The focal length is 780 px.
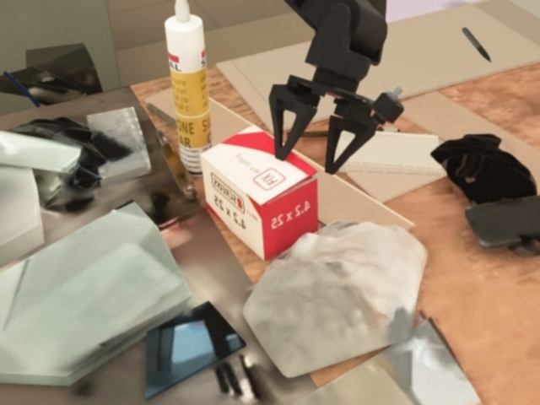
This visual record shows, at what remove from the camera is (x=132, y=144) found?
1.135 metres

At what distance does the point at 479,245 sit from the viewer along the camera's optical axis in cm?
92.6

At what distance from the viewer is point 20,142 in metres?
1.115

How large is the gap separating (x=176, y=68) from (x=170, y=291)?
0.288 meters

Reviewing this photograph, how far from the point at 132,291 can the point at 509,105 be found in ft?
2.190

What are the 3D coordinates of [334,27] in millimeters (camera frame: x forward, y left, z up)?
(937, -77, 209)

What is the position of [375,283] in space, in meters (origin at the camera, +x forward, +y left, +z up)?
(0.864, -0.117, -0.090)

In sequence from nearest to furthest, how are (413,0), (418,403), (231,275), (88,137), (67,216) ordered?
(418,403), (231,275), (67,216), (88,137), (413,0)

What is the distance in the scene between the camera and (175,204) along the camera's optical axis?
104.4 cm

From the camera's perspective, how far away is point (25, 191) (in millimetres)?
1023

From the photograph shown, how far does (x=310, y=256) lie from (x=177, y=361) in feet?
0.642

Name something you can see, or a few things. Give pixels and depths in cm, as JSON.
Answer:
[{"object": "clear plastic bag", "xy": [315, 292], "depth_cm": 86.5}, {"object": "dark pane", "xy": [183, 346], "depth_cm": 84.0}, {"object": "dark phone", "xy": [522, 220], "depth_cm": 95.0}, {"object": "green glass panes", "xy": [110, 284], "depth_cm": 90.3}]

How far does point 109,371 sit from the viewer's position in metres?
0.824

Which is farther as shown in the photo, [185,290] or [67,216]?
[67,216]

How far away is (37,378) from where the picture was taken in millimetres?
806

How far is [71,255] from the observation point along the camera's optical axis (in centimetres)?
94.6

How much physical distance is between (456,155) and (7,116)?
693mm

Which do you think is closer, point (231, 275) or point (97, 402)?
point (97, 402)
